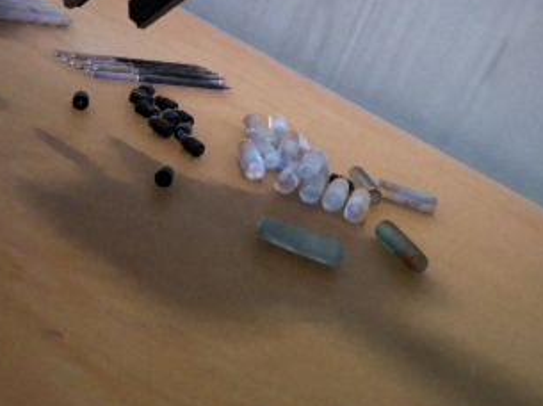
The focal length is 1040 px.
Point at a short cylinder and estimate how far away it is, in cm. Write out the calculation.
Location: (291, 234)
Edge pixels: (258, 225), (343, 257)
Apparent size = sqrt((343 - 258)^2 + (257 - 225)^2) = 91 px
Real size ≈ 3.8 cm
Distance from the camera = focal length * real size / apparent size = 1040 * 3.8 / 91 = 43.4 cm
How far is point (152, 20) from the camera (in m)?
0.463
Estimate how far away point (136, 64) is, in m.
0.614
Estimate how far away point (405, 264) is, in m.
0.482
